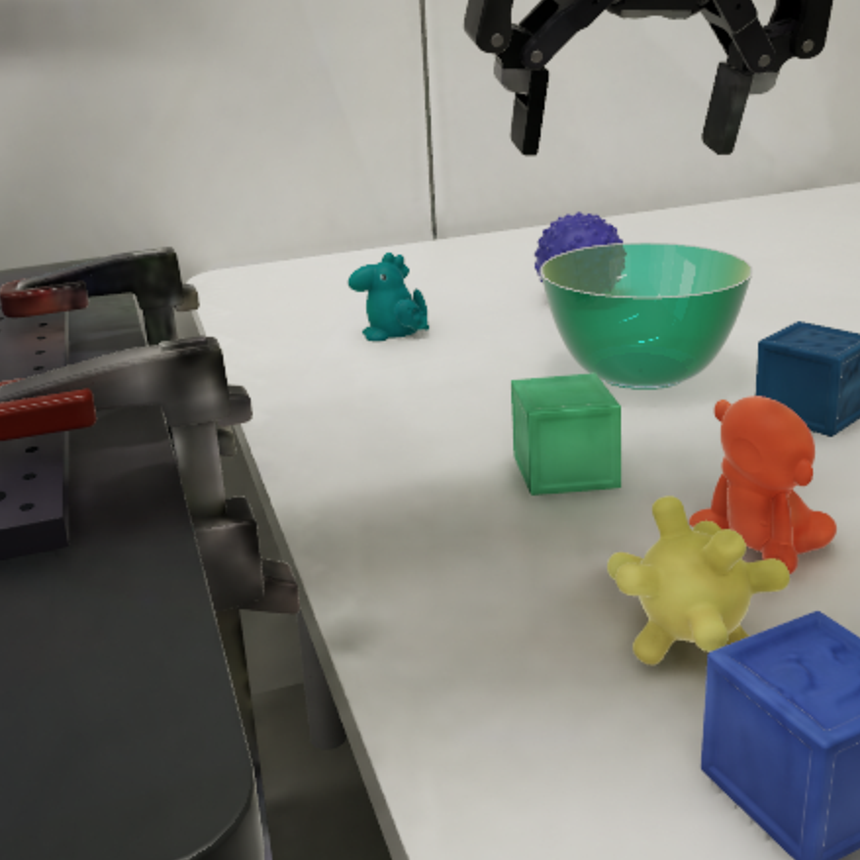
[request] Would a 20 centimeters slot accommodate the green bowl at (631, 286) widthwise?
[reply] Yes.
[request] Which of these is closer to the viewer: the red orange toy animal at (766, 426) or the dark blue block at (813, 379)? Tell me briefly.
[reply] Looks like the red orange toy animal.
